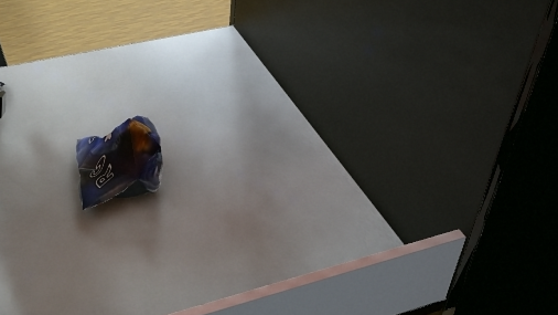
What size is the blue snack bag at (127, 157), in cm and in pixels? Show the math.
Physical size ≈ 10.9 cm
Edges: (79, 170), (160, 150)
Apparent size = √((160 - 79)² + (170 - 150)²) = 83 px
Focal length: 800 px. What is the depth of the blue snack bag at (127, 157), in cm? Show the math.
Distance = focal length × physical size / apparent size = 800 × 10.9 / 83 = 105.1 cm
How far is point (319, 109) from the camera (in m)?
1.12
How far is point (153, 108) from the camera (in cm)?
117.2
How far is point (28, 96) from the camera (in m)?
1.19
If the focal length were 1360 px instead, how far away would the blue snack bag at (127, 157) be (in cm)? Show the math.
Distance = focal length × physical size / apparent size = 1360 × 10.9 / 83 = 178.6 cm
